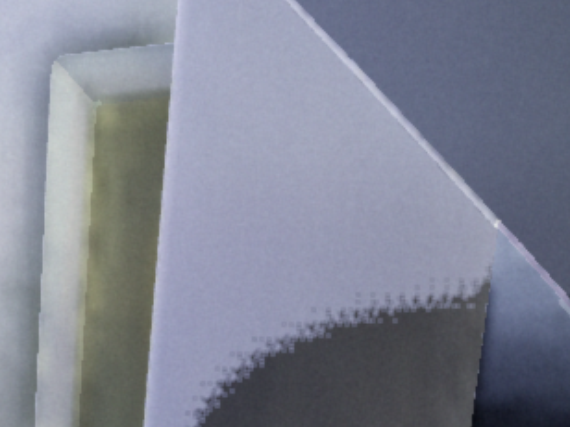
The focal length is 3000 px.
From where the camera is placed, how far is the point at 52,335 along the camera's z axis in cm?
60.6

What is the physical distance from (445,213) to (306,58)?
0.165 ft

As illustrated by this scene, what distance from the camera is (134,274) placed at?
589mm

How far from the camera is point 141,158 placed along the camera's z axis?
578 millimetres

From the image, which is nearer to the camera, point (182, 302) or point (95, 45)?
point (182, 302)

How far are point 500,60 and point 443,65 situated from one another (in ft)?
0.058

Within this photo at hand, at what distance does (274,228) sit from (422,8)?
0.068m

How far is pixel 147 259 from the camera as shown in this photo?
1.933 ft

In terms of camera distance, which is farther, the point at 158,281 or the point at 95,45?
the point at 95,45

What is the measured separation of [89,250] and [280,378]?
131 millimetres

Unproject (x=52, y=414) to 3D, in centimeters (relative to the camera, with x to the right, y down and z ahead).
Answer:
(-4.7, 4.1, 61.2)

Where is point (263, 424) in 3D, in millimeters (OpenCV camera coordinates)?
(-3, 33, 467)

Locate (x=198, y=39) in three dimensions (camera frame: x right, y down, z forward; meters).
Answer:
(-0.014, -0.028, 0.478)

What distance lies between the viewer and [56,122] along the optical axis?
23.15 inches

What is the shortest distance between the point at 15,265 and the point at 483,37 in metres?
0.246

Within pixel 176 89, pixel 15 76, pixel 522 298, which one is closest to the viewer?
pixel 522 298

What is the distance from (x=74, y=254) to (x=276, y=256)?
0.454 feet

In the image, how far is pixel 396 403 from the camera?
417 mm

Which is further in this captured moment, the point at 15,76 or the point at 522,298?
the point at 15,76

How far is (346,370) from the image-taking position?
0.433 metres

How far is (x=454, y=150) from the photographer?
0.392 m

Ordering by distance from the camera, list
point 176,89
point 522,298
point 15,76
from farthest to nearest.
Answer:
point 15,76 > point 176,89 > point 522,298

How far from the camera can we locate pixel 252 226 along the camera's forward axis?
464mm
